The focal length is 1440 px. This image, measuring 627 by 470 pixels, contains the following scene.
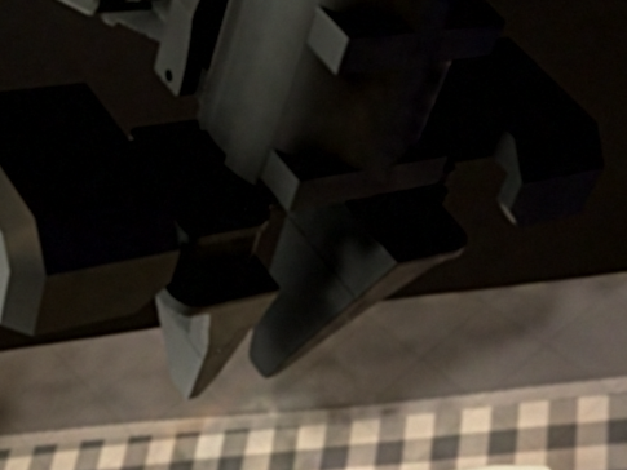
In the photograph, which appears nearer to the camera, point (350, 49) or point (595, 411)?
point (350, 49)

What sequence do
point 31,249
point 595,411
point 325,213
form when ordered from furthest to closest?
point 595,411
point 325,213
point 31,249

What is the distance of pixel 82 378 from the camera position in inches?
22.96

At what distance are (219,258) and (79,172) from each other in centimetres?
4.7

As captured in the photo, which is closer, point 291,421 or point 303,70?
point 303,70

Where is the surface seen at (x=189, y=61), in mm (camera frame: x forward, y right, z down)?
(367, -31, -44)

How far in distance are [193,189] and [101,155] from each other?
0.033m

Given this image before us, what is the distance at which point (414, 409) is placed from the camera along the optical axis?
1.665 feet

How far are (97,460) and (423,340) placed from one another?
0.133 meters

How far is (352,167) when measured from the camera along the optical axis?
1.159ft

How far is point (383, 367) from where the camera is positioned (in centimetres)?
52.6

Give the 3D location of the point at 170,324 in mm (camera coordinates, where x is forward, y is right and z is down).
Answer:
(409, -40, 25)

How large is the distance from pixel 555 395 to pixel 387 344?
73 millimetres

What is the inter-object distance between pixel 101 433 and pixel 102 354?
1.62 inches

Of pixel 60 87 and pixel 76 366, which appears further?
pixel 76 366

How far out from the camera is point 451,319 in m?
0.529

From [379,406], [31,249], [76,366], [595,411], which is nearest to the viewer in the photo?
[31,249]

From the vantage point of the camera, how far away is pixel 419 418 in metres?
0.504

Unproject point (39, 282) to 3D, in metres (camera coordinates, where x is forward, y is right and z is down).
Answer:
(0.316, -0.059, 0.010)

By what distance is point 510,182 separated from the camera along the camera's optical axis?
1.308 ft

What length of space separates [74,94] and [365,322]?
0.718ft

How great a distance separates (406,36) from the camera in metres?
0.329

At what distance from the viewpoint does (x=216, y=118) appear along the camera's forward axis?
0.361 meters
